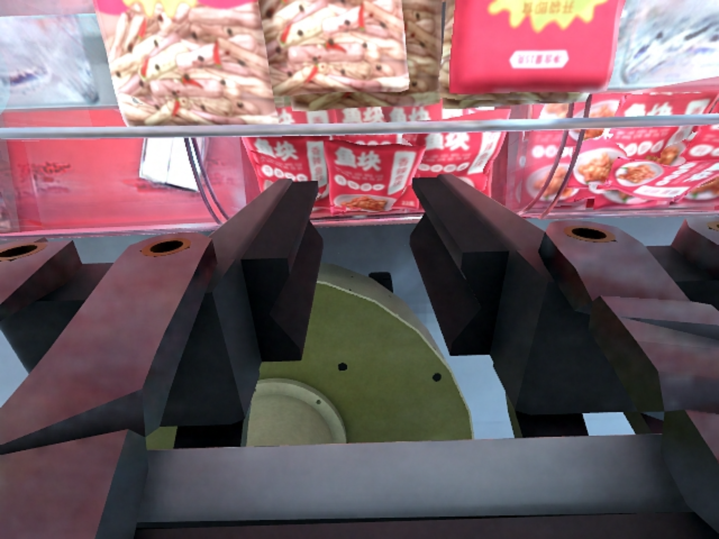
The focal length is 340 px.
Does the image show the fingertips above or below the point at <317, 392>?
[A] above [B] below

A

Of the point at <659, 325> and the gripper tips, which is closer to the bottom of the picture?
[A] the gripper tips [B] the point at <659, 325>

B

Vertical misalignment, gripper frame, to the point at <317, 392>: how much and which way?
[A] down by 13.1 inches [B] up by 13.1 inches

A

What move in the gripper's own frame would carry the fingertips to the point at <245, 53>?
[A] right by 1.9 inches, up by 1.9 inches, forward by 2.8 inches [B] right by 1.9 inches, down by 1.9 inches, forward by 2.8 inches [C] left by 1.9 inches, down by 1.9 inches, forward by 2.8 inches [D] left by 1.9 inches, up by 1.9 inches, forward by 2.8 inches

D

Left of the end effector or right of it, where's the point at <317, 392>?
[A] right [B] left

B

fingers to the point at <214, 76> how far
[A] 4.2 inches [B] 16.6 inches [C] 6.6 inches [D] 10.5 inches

A

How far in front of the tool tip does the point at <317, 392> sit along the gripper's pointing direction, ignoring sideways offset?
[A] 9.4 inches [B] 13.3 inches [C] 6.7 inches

A

